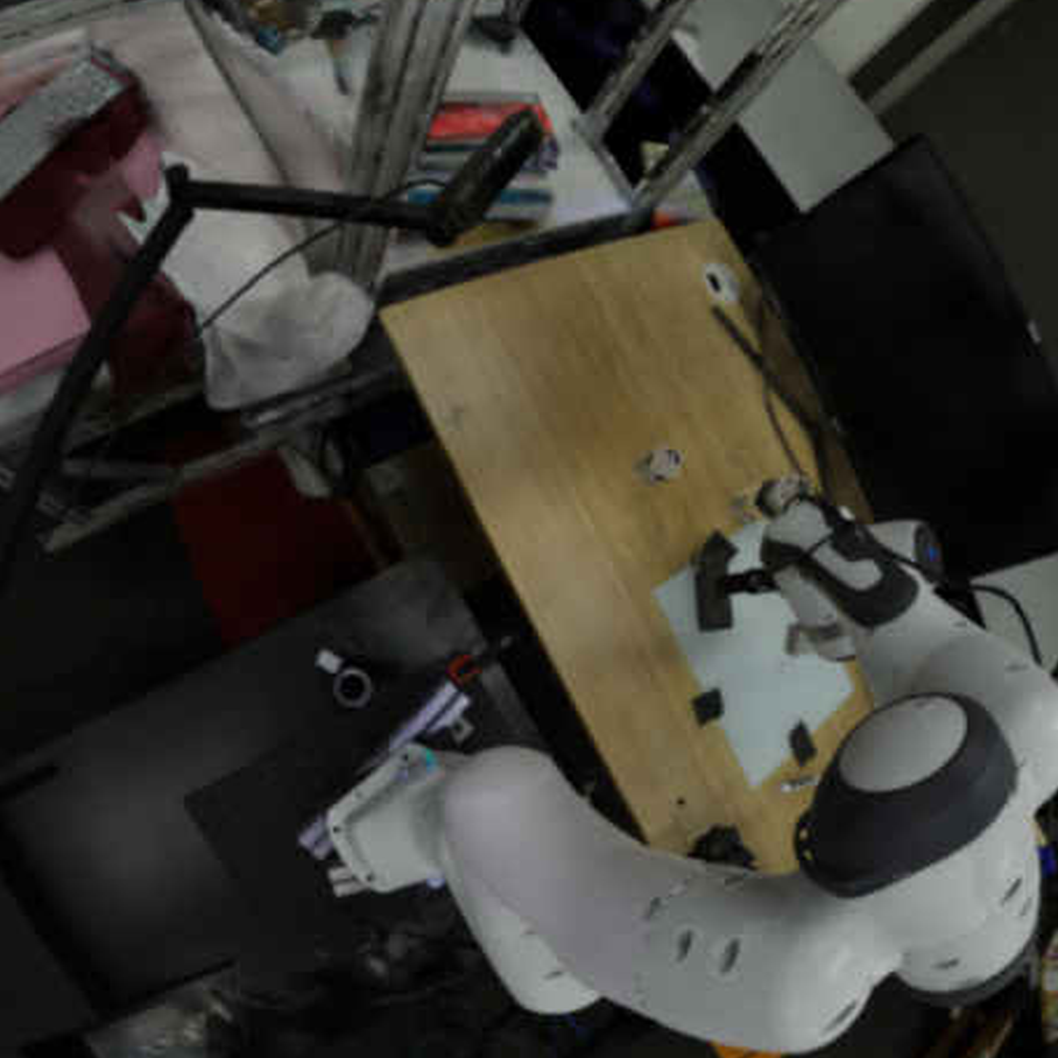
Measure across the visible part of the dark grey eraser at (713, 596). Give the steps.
Real size ~ 12.8 cm
Opposite edges: (709, 550), (716, 631)
Size in the image = sqrt((716 - 709)**2 + (631 - 550)**2) = 81 px
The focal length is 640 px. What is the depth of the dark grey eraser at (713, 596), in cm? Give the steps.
Depth = focal length * real size / size in the image = 640 * 12.8 / 81 = 101.1 cm
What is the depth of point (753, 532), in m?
1.049
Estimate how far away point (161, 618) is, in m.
1.346
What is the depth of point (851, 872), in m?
0.223
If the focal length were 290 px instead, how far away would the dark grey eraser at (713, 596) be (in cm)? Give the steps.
Depth = focal length * real size / size in the image = 290 * 12.8 / 81 = 45.8 cm
